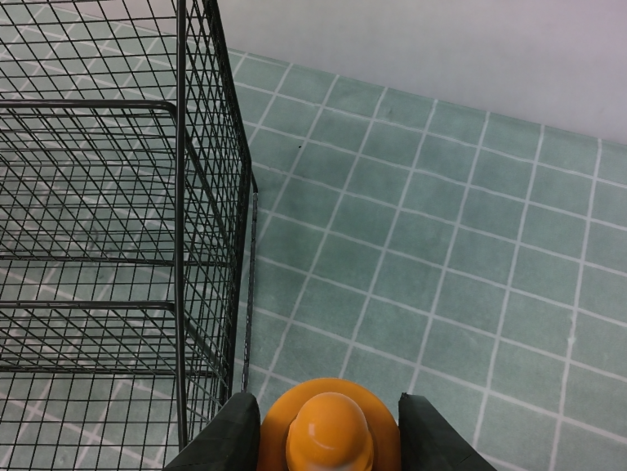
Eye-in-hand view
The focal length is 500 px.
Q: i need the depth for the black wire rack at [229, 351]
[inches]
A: 12.2 inches
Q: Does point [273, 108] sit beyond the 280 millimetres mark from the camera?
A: yes
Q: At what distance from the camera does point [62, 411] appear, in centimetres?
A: 34.2 centimetres
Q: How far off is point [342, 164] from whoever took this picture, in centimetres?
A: 42.5 centimetres
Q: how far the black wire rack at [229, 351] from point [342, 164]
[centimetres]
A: 19.1 centimetres
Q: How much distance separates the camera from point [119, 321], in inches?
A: 14.5 inches
